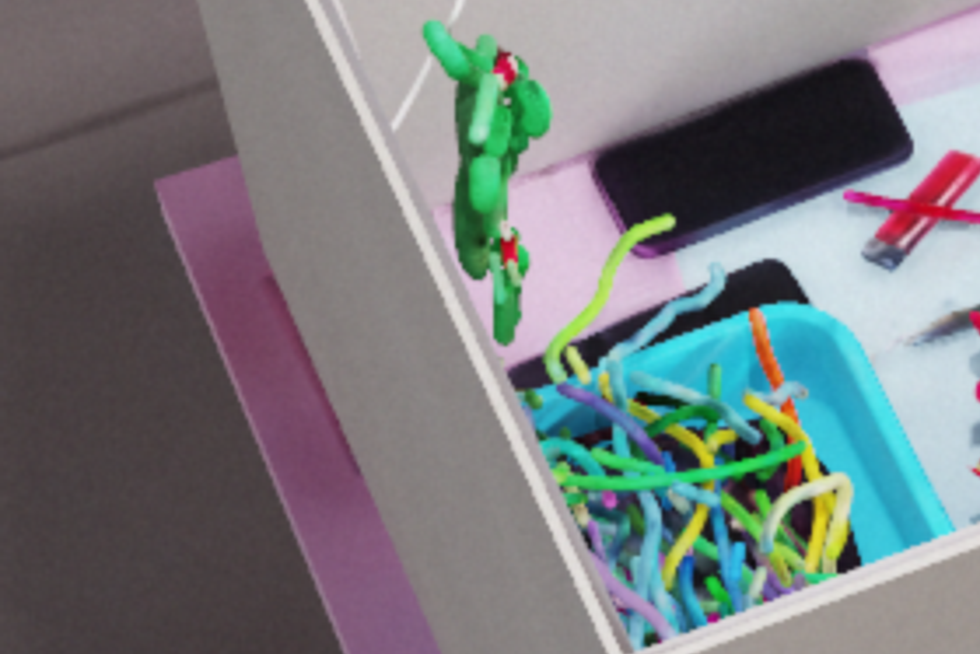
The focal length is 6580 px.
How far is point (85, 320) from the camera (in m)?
4.56
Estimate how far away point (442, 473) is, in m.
3.05
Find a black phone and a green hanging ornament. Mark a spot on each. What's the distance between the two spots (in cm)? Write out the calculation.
Black phone: at (754, 162), depth: about 361.1 cm
Green hanging ornament: at (488, 148), depth: about 303.4 cm
Gap in the image plane: about 7.1 cm
Depth gap = 361.1 - 303.4 = 57.7 cm
Distance = sqrt(gap in the image plane^2 + depth gap^2) = sqrt(7.1^2 + 57.7^2) = 58.1 cm
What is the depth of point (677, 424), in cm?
337.4
